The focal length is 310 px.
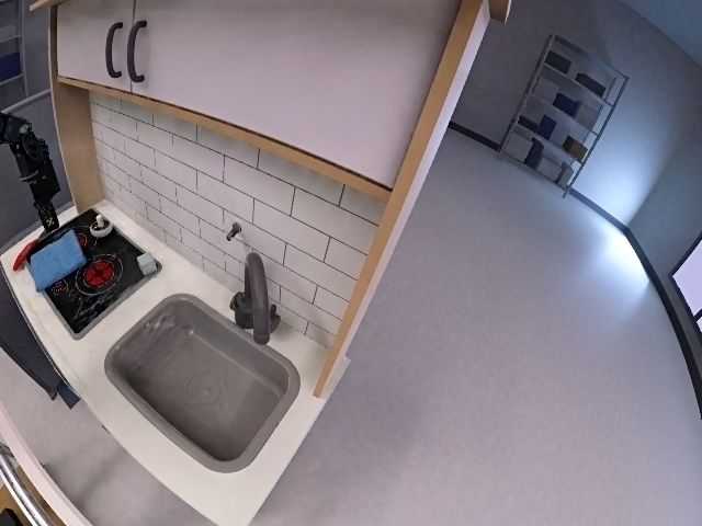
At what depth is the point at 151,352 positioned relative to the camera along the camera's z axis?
0.404 metres

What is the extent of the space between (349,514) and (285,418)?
0.582 metres

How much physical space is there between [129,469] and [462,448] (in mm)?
1010

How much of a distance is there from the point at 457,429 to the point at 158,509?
37.29 inches

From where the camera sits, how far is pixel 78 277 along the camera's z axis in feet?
1.233

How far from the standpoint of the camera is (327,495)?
67.8cm

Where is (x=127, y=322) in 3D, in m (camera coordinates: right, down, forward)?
(-0.322, 0.086, 0.364)

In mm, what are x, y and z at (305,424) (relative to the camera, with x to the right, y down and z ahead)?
(-56, 198, 343)

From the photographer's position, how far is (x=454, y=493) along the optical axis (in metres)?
0.737

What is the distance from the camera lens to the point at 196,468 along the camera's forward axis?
0.266 m

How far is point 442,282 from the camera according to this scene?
1.439 m

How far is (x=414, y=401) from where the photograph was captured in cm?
95.8

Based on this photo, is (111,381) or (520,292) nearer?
(111,381)

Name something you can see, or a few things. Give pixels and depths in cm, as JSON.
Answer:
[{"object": "tap spout", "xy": [252, 266], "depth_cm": 30.9}, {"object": "blue cloth", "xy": [68, 248], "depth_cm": 39.8}]

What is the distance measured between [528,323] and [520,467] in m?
0.754

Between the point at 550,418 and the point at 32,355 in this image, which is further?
the point at 550,418

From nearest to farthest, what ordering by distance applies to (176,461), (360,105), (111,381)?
(360,105) < (176,461) < (111,381)

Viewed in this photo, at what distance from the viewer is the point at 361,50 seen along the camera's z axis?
0.147 m
